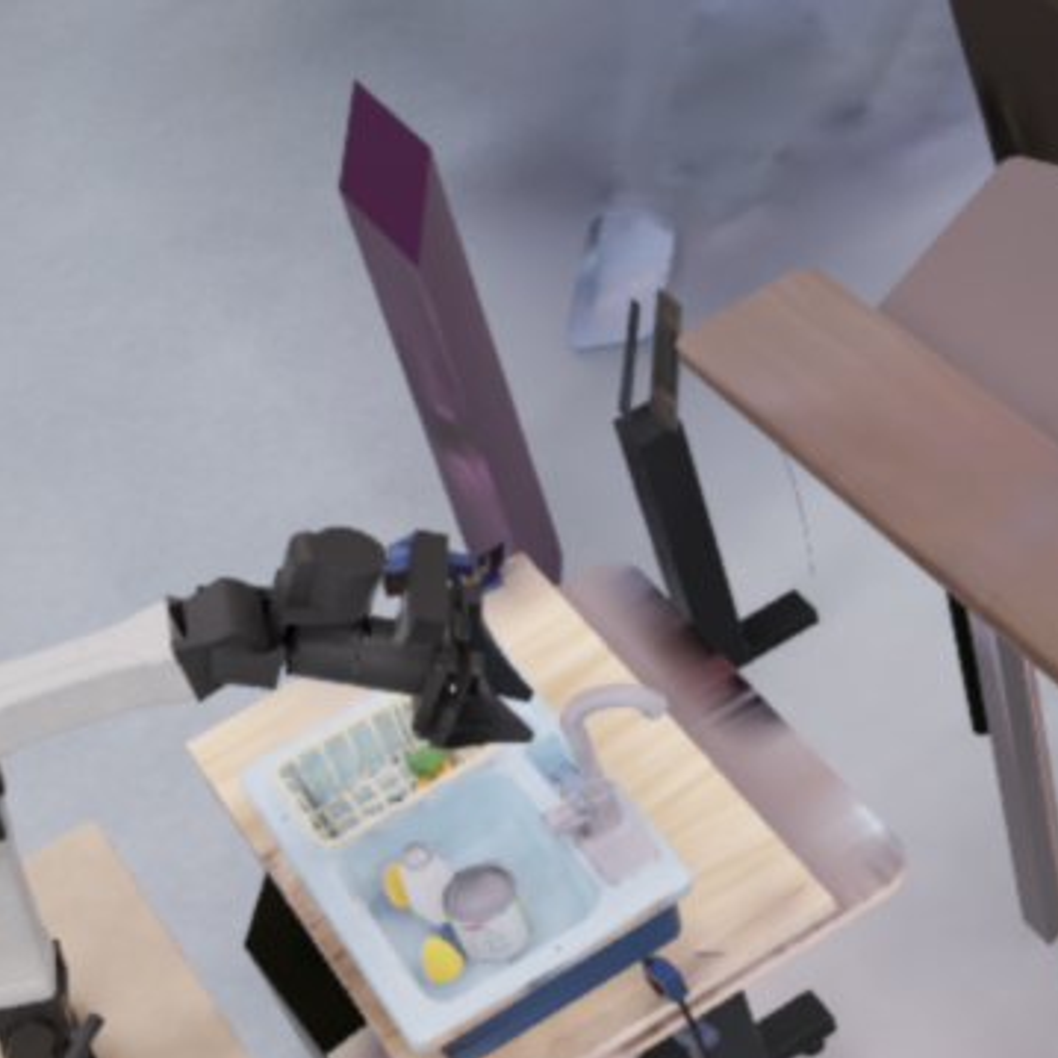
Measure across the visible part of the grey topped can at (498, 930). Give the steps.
Real size ≈ 6.1 cm
Edges: (466, 948), (530, 913)
Apparent size = √((530 − 466)² + (948 − 913)²) = 73 px
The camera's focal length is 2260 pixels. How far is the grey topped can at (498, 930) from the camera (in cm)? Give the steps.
Distance = focal length × real size / apparent size = 2260 × 6.1 / 73 = 188.8 cm
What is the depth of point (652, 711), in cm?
180.3
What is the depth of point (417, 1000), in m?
1.835
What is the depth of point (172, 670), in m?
1.686
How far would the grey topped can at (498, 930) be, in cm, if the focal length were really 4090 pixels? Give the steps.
Distance = focal length × real size / apparent size = 4090 × 6.1 / 73 = 341.8 cm
